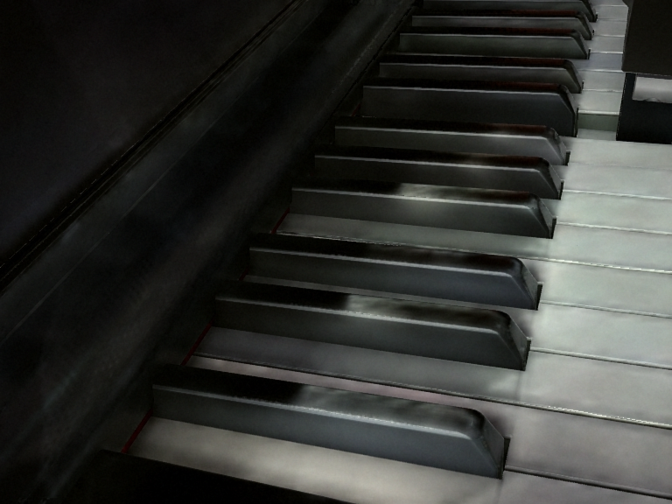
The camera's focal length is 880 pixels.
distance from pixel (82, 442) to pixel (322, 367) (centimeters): 7.4
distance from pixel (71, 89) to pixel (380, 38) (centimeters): 23.6
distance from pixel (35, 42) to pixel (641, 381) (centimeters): 18.4
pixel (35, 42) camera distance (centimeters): 22.1
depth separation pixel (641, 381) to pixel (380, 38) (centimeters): 18.8
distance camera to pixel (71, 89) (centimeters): 22.1
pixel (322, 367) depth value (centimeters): 25.8
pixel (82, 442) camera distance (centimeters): 21.4
